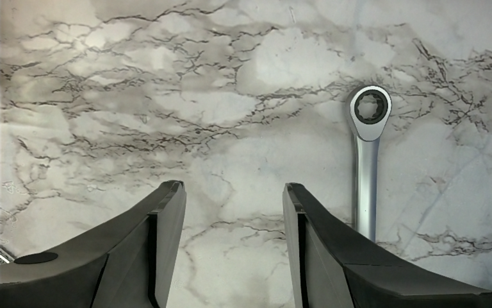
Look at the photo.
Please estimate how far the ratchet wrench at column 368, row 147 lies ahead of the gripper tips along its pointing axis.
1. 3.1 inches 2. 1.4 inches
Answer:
1
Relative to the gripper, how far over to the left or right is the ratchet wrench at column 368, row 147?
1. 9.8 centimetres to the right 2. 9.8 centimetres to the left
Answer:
1
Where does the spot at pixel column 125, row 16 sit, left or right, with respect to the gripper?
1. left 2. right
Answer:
1
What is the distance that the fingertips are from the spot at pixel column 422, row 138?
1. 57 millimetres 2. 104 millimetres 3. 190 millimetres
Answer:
3
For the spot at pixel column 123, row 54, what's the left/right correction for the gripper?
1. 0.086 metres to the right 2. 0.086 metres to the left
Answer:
2
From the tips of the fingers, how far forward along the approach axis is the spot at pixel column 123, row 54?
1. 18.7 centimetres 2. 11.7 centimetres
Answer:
2
